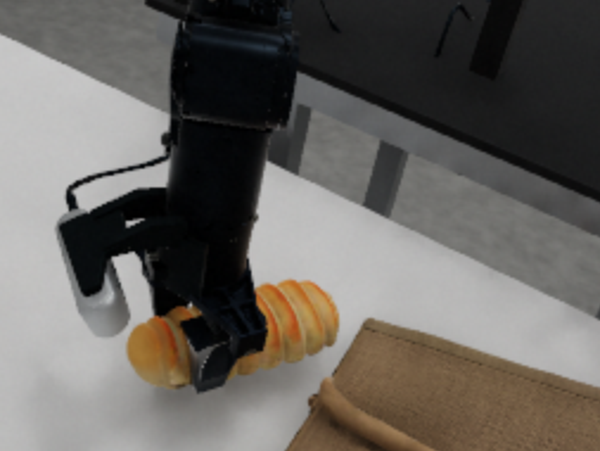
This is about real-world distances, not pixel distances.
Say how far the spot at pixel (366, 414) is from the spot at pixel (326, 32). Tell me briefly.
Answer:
About 473 millimetres.
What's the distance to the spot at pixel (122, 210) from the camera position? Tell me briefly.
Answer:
537 millimetres or so.
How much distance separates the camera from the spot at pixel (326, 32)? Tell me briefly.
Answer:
About 949 millimetres from the camera.
